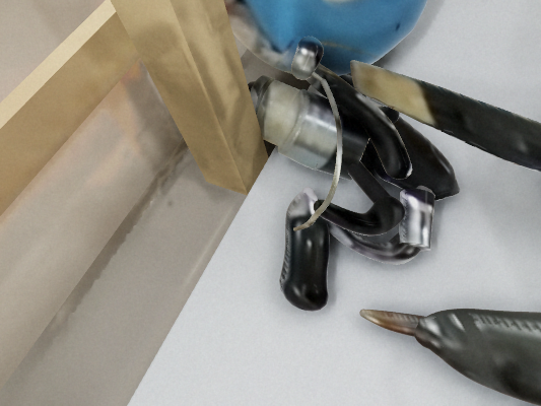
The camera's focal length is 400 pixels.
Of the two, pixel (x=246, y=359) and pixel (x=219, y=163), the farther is pixel (x=219, y=163).
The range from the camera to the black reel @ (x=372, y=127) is 19.1 cm.
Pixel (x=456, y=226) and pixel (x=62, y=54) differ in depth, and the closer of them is pixel (x=62, y=54).
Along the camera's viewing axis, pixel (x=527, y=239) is 19.1 cm out.
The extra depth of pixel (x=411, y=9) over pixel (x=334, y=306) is 5.1 cm.
